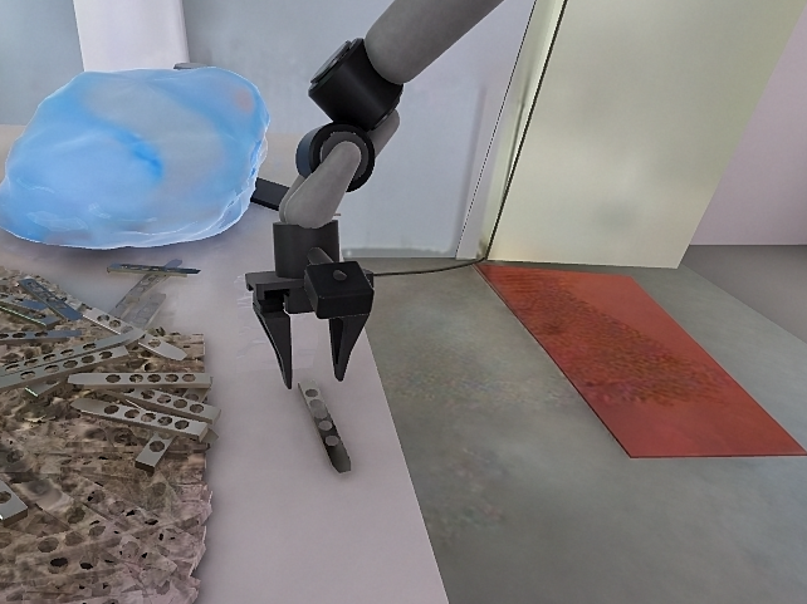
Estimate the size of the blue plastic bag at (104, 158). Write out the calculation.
True size ≈ 35.8 cm
Opposite edges: (6, 160), (266, 155)
Apparent size = √((266 − 6)² + (160 − 155)²) = 260 px
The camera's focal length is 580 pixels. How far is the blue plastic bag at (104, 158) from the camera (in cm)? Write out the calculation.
Depth = focal length × true size ÷ apparent size = 580 × 35.8 ÷ 260 = 79.9 cm
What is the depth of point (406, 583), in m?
0.393
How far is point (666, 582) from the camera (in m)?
1.278
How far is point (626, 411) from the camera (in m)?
1.763
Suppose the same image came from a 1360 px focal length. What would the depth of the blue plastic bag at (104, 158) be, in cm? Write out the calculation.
Depth = focal length × true size ÷ apparent size = 1360 × 35.8 ÷ 260 = 187.3 cm
